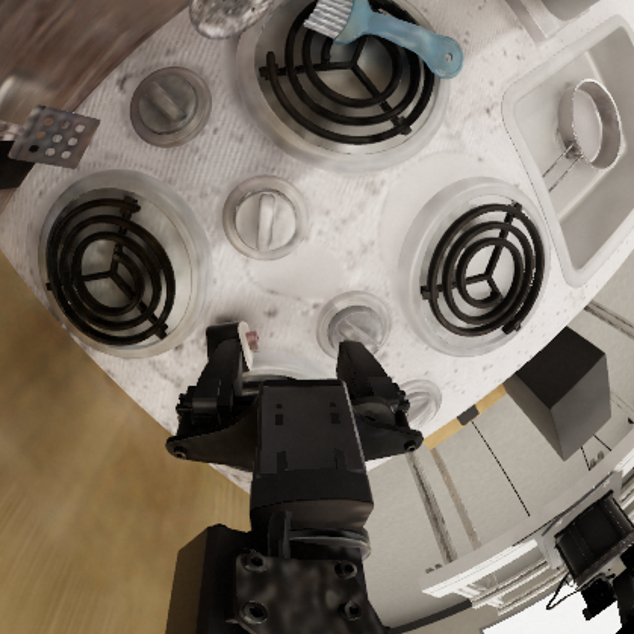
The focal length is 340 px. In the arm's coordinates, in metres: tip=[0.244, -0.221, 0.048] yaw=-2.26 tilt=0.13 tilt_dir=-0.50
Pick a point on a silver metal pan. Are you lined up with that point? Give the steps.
Silver metal pan: pixel (584, 135)
Spot straight below the gripper: (287, 314)
Error right in the image ≈ 0.326 m
Error up in the image ≈ 0.172 m
Image right, in the arm's axes = (cos(yaw), sin(yaw)) = (cos(-2.26), sin(-2.26)) = (-0.636, -0.772)
Image up, in the arm's axes = (-sin(yaw), cos(yaw)) = (0.772, -0.636)
Move = error right * image right + error up * image up = 0.326 * (-0.636, -0.772) + 0.172 * (0.772, -0.636) = (-0.075, -0.361) m
Target = tip + move = (0.244, -0.221) + (-0.075, -0.361) = (0.169, -0.582) m
Distance to move = sqrt((-0.075)^2 + (-0.361)^2) = 0.369 m
Lined up (within 0.02 m)? 0.369 >= 0.02, so no
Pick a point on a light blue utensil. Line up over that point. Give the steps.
Light blue utensil: pixel (333, 14)
Spot straight below the gripper: (287, 314)
Error right in the image ≈ 0.023 m
Error up in the image ≈ 0.187 m
Image right, in the arm's axes = (cos(yaw), sin(yaw)) = (cos(-2.26), sin(-2.26)) = (-0.636, -0.772)
Image up, in the arm's axes = (-sin(yaw), cos(yaw)) = (0.772, -0.636)
Move = error right * image right + error up * image up = 0.023 * (-0.636, -0.772) + 0.187 * (0.772, -0.636) = (0.130, -0.137) m
Target = tip + move = (0.244, -0.221) + (0.130, -0.137) = (0.374, -0.358) m
Distance to move = sqrt(0.130^2 + (-0.137)^2) = 0.189 m
Lined up to begin with (within 0.02 m)? 0.189 >= 0.02, so no
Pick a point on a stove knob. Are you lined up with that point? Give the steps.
Stove knob: pixel (171, 112)
Spot straight below the gripper: (287, 314)
Error right in the image ≈ -0.069 m
Error up in the image ≈ 0.129 m
Image right, in the arm's axes = (cos(yaw), sin(yaw)) = (cos(-2.26), sin(-2.26)) = (-0.636, -0.772)
Image up, in the arm's axes = (-sin(yaw), cos(yaw)) = (0.772, -0.636)
Move = error right * image right + error up * image up = -0.069 * (-0.636, -0.772) + 0.129 * (0.772, -0.636) = (0.143, -0.029) m
Target = tip + move = (0.244, -0.221) + (0.143, -0.029) = (0.387, -0.250) m
Distance to move = sqrt(0.143^2 + (-0.029)^2) = 0.146 m
Lined up (within 0.02 m)? 0.146 >= 0.02, so no
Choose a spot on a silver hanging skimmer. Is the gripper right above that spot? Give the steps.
Silver hanging skimmer: pixel (257, 0)
Spot straight below the gripper: (287, 314)
Error right in the image ≈ -0.017 m
Error up in the image ≈ 0.173 m
Image right, in the arm's axes = (cos(yaw), sin(yaw)) = (cos(-2.26), sin(-2.26)) = (-0.636, -0.772)
Image up, in the arm's axes = (-sin(yaw), cos(yaw)) = (0.772, -0.636)
Move = error right * image right + error up * image up = -0.017 * (-0.636, -0.772) + 0.173 * (0.772, -0.636) = (0.144, -0.097) m
Target = tip + move = (0.244, -0.221) + (0.144, -0.097) = (0.388, -0.318) m
Distance to move = sqrt(0.144^2 + (-0.097)^2) = 0.174 m
Lined up (within 0.02 m)? 0.174 >= 0.02, so no
